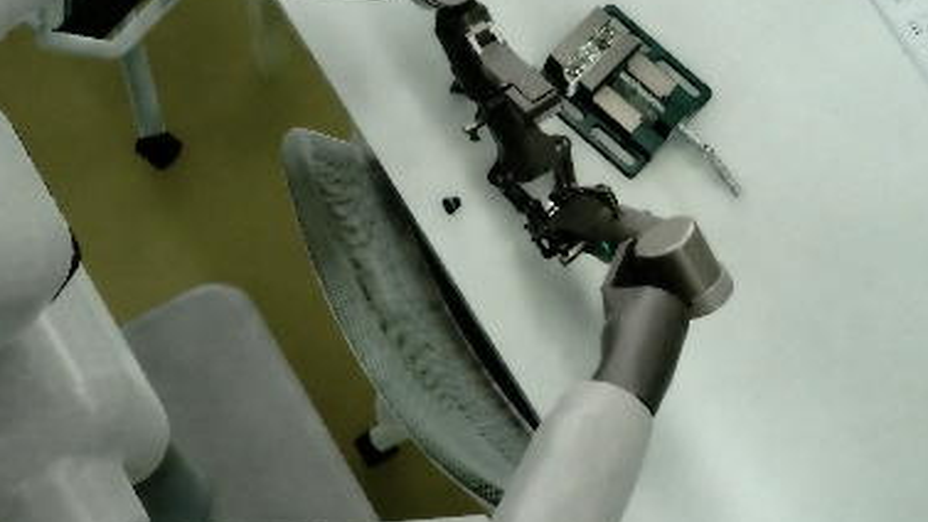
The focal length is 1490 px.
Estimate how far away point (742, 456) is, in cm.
151.7
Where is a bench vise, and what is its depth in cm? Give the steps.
Position in the image: (626, 124)
Edges: (610, 163), (691, 71)
Apparent span = sqrt((691 - 610)**2 + (163 - 71)**2) = 123 px
True span ~ 13.8 cm
Depth = focal length * true span / apparent span = 1490 * 13.8 / 123 = 167.2 cm
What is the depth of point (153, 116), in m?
2.185
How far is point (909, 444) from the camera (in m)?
1.544
